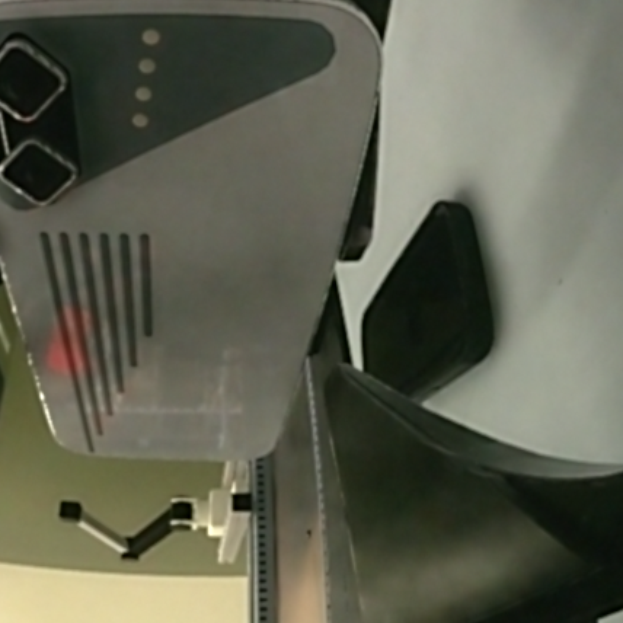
- farther from camera: the black phone case @ x=479, y=348 or point x=288, y=185?
= black phone case @ x=479, y=348
- How much is the distance from point x=89, y=320 to point x=216, y=406 (centimeters)? Roughly is fine. Leave out the unit.
= 5
- Can you tell if point x=239, y=374 is more than 40 cm away from the camera? (Y/N)
= N
